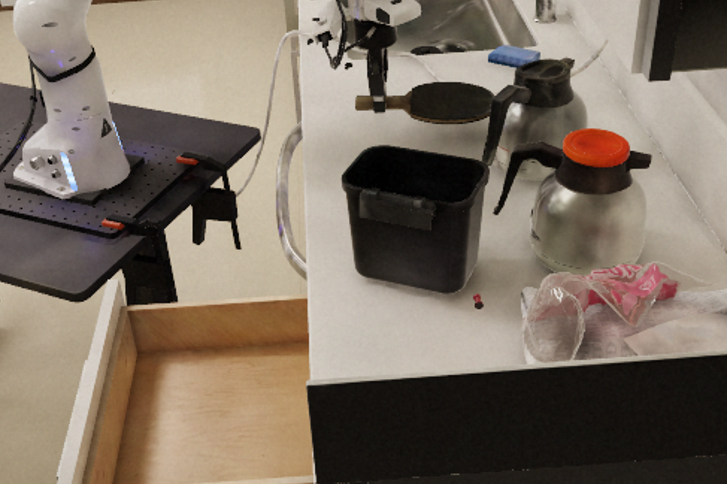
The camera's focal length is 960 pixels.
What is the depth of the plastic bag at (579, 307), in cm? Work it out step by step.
True span: about 19.5 cm
Opposite edges: (524, 337), (661, 263)
Span in the image = sqrt((661 - 524)^2 + (337 - 263)^2) = 156 px
Depth = focal length * true span / span in the image = 960 * 19.5 / 156 = 120.0 cm
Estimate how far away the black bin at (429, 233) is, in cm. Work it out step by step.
True span: about 19.5 cm
Opposite edges: (399, 285), (420, 151)
Span in the image = sqrt((420 - 399)^2 + (285 - 151)^2) = 136 px
Depth = focal length * true span / span in the image = 960 * 19.5 / 136 = 137.6 cm
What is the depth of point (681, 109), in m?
1.55
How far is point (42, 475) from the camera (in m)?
2.31
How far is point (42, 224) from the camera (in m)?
1.73
